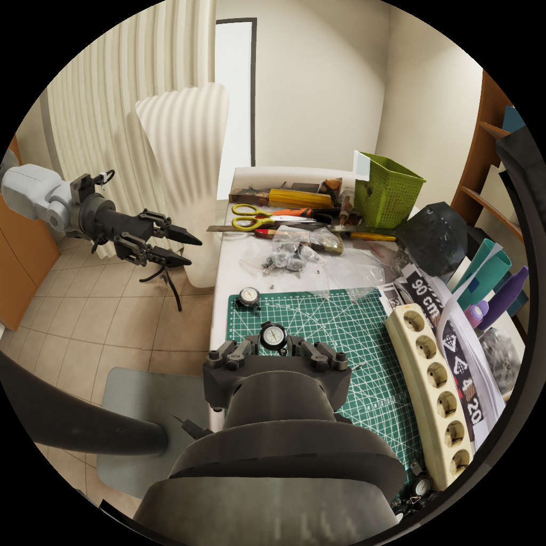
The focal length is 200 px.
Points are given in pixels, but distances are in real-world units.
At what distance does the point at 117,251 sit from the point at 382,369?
0.411 meters

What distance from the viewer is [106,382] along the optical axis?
1.886 ft

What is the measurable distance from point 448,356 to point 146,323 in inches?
54.88

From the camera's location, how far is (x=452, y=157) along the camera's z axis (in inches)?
35.85

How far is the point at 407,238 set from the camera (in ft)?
1.300

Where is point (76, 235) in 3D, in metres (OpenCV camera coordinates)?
(-0.384, -0.072, 0.257)

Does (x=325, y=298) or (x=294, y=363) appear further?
(x=325, y=298)

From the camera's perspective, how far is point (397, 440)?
156 mm

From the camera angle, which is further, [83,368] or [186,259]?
[83,368]

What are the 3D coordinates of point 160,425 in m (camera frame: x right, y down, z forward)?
(-0.410, 0.555, 0.505)

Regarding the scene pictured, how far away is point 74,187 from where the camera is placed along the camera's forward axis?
0.183 m

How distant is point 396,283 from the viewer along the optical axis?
0.332 metres

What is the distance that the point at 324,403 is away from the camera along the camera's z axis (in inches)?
2.58

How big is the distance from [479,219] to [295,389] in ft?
5.327

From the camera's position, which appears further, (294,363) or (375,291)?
(375,291)

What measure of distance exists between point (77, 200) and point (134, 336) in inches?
43.52

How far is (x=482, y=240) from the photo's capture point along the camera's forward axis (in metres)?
0.678
